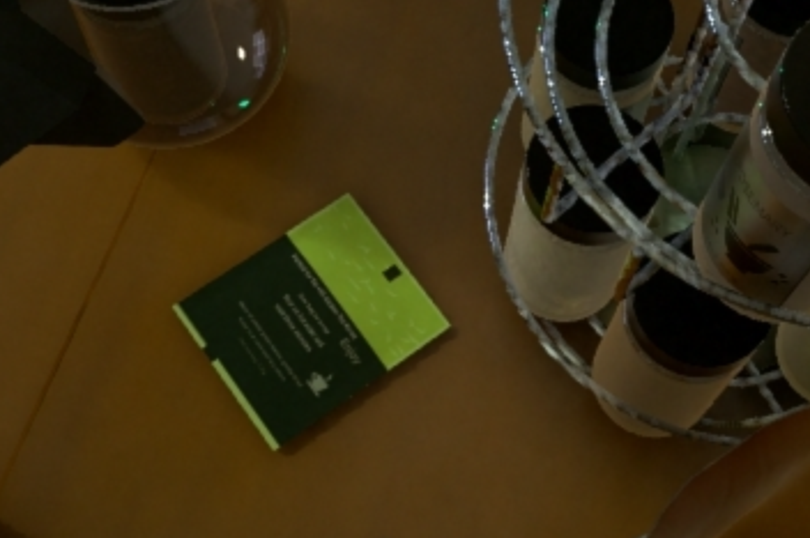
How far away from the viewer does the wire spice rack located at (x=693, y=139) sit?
approx. 19.7 inches
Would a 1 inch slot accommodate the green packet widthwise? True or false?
false
